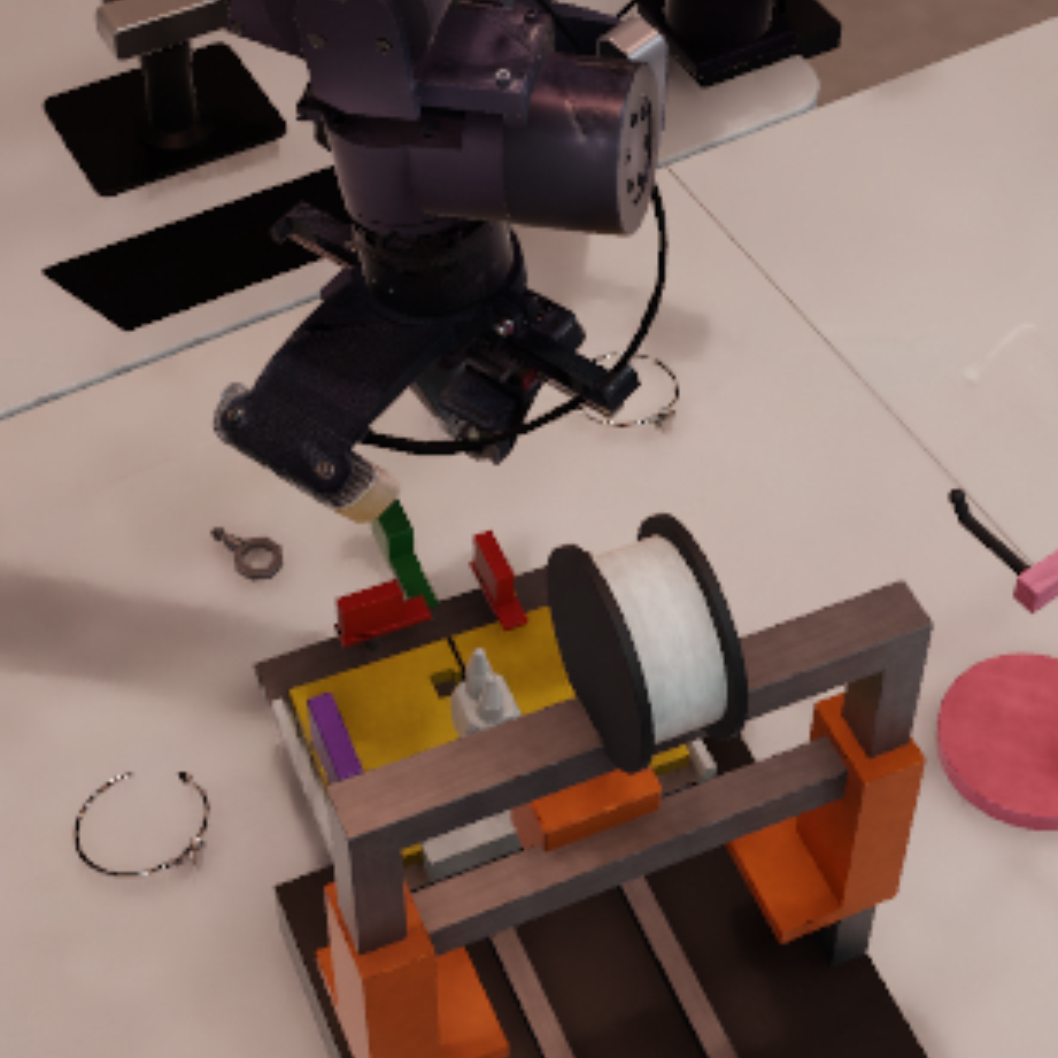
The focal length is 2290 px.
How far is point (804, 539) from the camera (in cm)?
105.9
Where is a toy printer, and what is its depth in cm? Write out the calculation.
Location: (577, 956)
Edges: (276, 908), (875, 913)
Apparent span = √((875 − 276)² + (913 − 908)²) = 599 px
Physical span ≈ 22.8 cm
Distance from the camera = focal length × physical span / apparent span = 2290 × 22.8 / 599 = 87.2 cm
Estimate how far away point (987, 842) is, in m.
0.948
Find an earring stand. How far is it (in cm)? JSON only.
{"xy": [1008, 759], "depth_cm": 96.4}
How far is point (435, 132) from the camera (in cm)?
79.4
